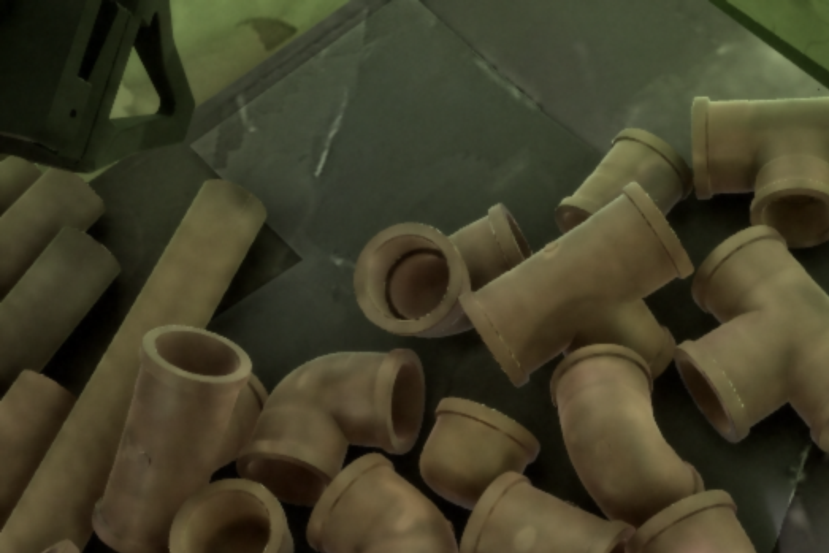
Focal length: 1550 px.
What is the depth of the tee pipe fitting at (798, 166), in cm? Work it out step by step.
Physical size ~ 5.1 cm
Endpoints: (795, 98), (802, 246)
Size in pixels = sqrt((802 - 795)**2 + (246 - 98)**2) = 148 px
Depth = focal length * physical size / size in pixels = 1550 * 5.1 / 148 = 53.4 cm
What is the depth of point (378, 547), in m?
0.469
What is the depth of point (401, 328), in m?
0.500
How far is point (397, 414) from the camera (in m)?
0.525
